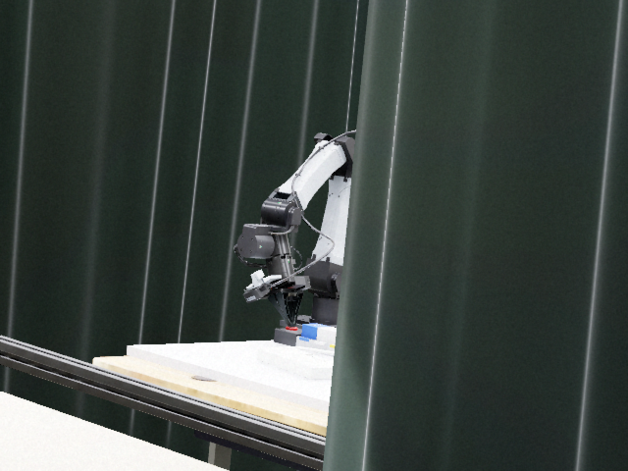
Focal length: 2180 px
**Is it the spot at (507, 376) or the spot at (184, 31) that's farther from the camera?**
The spot at (184, 31) is more distant.

**Depth estimate for the spot at (137, 45), please.**
Roughly 5.50 m.

**Relative to the spot at (409, 195), how far back does the spot at (274, 167) sit?**
Depth difference is 3.14 m.

**From where this photo was taken, how far away is the spot at (29, 393)?**
Roughly 5.41 m from the viewpoint.

**What is the Euclidean distance between the spot at (477, 8) and the spot at (137, 45)?**
Around 2.92 m, point to point.

**Can you measure the spot at (29, 393) to the spot at (507, 376)?**
Estimated: 2.92 m.

